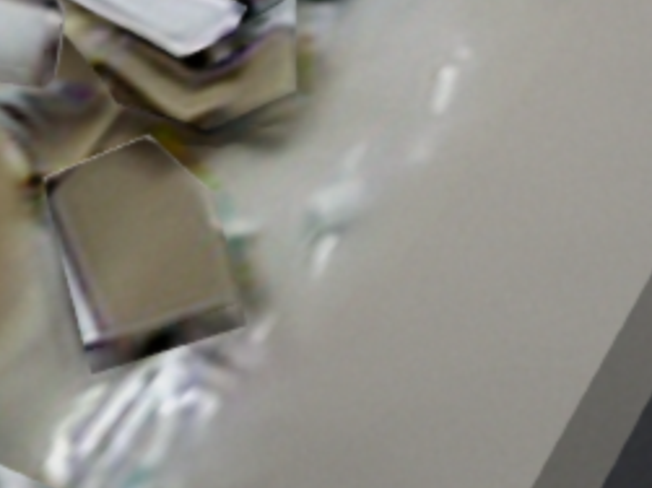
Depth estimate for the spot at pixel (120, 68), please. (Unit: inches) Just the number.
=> 24.8
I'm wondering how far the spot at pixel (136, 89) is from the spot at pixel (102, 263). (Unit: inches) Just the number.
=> 2.2
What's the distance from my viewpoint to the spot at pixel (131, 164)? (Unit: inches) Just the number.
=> 24.1
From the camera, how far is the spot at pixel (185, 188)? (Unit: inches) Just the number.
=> 23.7
